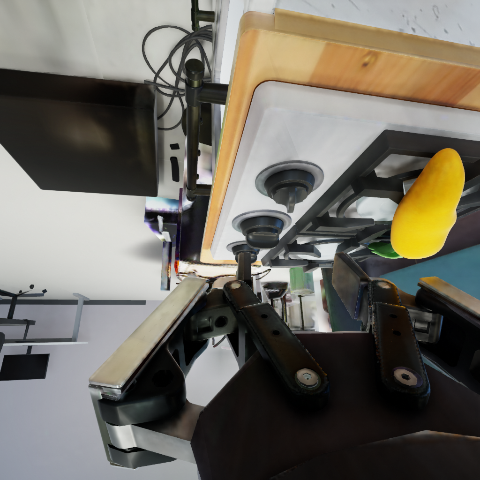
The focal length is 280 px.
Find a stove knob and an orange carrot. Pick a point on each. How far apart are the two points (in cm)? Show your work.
Stove knob: at (281, 184), depth ≈ 19.2 cm
Orange carrot: at (418, 234), depth ≈ 18.5 cm
Offset across the image ≈ 9.7 cm
Depth offset = 19.2 - 18.5 = 0.7 cm
Straight-line distance = √(offset across the image² + depth offset²) = √(9.7² + 0.7²) = 9.7 cm
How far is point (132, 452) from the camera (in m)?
0.076
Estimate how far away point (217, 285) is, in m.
0.134
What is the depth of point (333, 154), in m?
0.177
